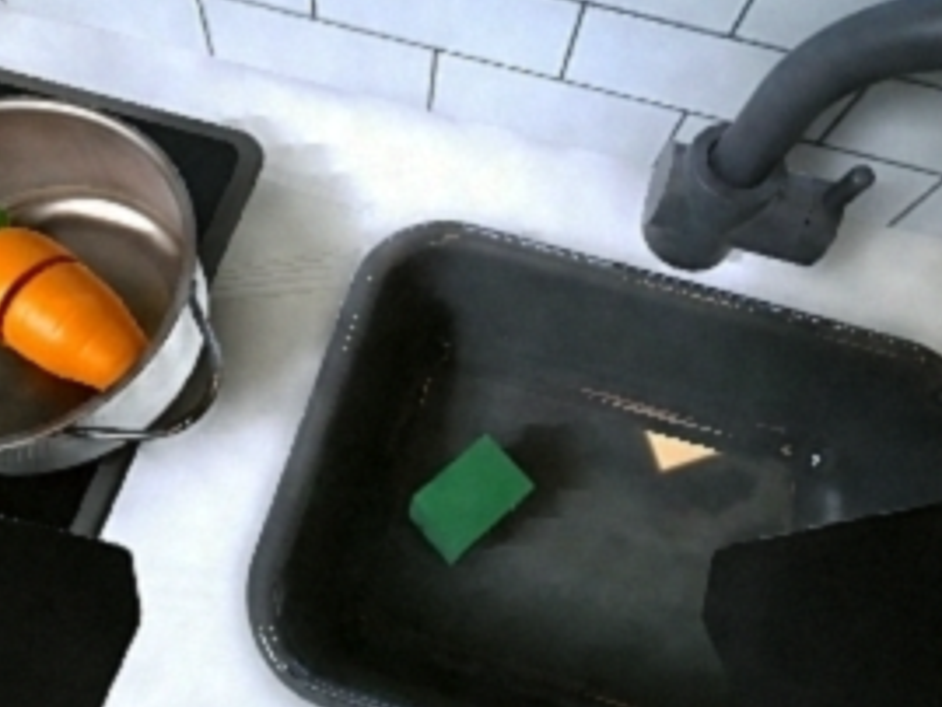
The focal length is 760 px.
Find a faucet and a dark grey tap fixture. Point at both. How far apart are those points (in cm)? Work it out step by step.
Faucet: at (698, 201), depth ≈ 26.5 cm
Dark grey tap fixture: at (817, 236), depth ≈ 26.7 cm
Offset across the image ≈ 4.4 cm
Depth offset = 26.7 − 26.5 = 0.2 cm
Straight-line distance = √(offset across the image² + depth offset²) = √(4.4² + 0.2²) = 4.4 cm
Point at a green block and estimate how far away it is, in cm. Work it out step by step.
Location: (463, 505)
Edges: (427, 535), (511, 459)
Apparent span = √((511 − 427)² + (535 − 459)²) = 113 px
Physical span ≈ 4.4 cm
Depth = focal length × physical span / apparent span = 760 × 4.4 / 113 = 29.6 cm
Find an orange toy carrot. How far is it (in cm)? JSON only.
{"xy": [1, 281], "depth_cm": 23.9}
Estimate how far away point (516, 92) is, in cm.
30.3
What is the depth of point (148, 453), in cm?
26.3
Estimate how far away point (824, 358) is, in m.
0.295
